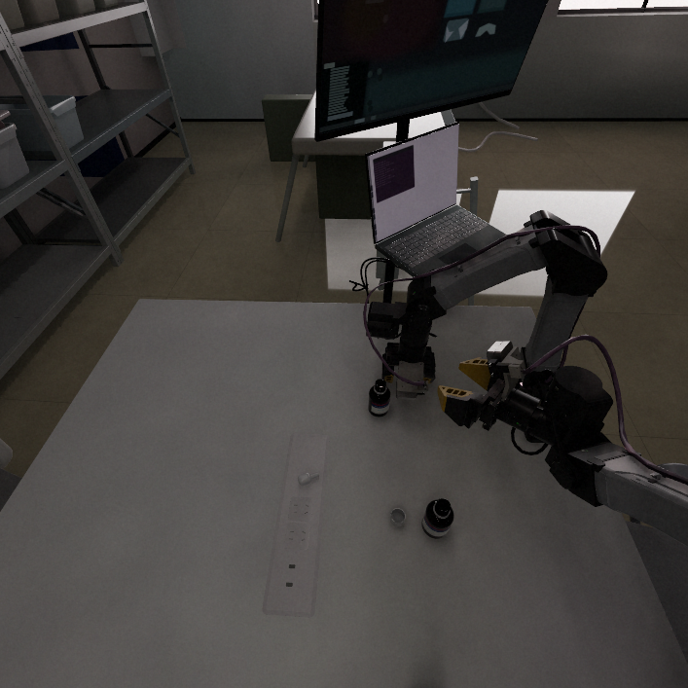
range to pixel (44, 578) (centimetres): 64.6
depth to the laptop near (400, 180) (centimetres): 105.7
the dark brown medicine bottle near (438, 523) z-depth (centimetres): 64.2
